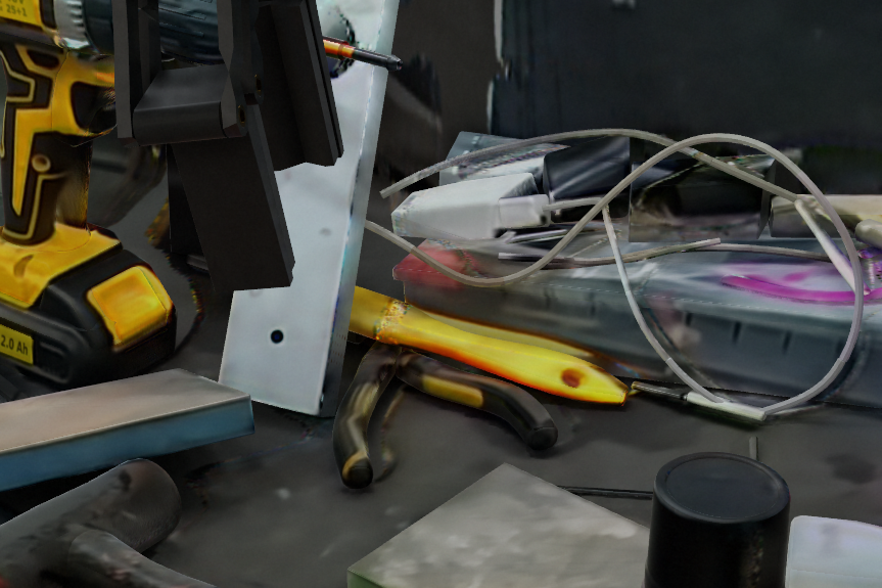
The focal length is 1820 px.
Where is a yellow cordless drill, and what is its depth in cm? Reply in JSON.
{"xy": [36, 288], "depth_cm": 83.0}
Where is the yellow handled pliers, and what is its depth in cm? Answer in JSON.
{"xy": [390, 358], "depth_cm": 82.3}
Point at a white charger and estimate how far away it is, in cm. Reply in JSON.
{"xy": [469, 212], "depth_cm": 87.9}
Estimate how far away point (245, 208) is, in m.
0.51
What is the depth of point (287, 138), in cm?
58.3
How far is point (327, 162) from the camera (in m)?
0.58
